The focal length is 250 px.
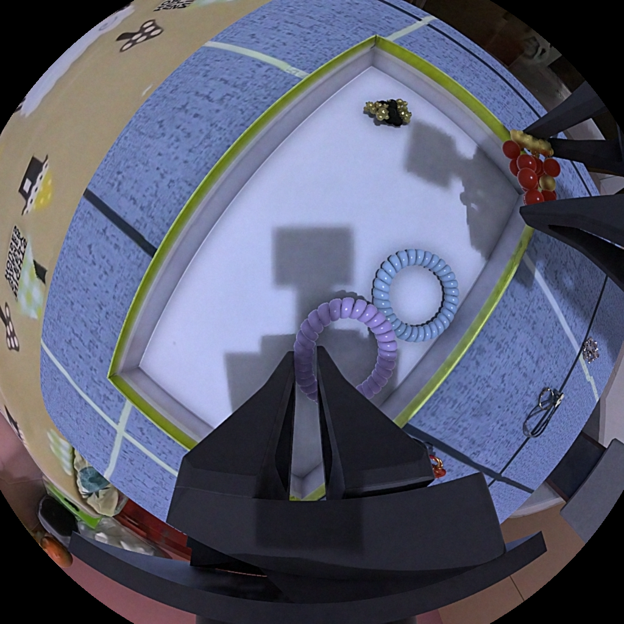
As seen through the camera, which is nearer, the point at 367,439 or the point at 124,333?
the point at 367,439

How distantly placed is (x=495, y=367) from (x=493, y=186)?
135 mm

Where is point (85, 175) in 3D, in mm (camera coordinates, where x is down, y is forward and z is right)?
(-167, 178, -279)

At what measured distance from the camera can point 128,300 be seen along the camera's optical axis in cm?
13.9

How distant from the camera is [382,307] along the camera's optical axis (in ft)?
0.426

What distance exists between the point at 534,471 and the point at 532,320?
0.728 ft

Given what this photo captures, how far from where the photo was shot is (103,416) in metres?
0.155

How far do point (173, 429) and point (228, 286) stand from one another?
0.097m

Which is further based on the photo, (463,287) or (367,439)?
(463,287)

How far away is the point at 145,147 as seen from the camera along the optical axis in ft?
0.392

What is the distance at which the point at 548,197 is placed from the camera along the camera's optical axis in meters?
0.071

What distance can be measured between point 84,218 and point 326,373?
0.213 meters

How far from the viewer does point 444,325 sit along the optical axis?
0.434ft

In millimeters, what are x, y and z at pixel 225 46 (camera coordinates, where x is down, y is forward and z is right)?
(-209, 104, -68)

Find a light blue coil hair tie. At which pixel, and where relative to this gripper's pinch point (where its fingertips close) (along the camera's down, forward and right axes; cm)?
(381, 283), offset (-3.7, 1.0, 4.0)

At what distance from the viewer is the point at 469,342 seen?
112 mm

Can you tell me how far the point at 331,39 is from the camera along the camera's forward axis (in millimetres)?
107

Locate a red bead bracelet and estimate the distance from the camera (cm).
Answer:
[529, 167], 6.7 cm

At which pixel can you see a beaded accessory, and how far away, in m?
(393, 117), 0.113 m

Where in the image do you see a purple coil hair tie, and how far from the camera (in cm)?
(373, 319), 10.7 cm

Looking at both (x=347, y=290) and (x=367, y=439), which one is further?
(x=347, y=290)
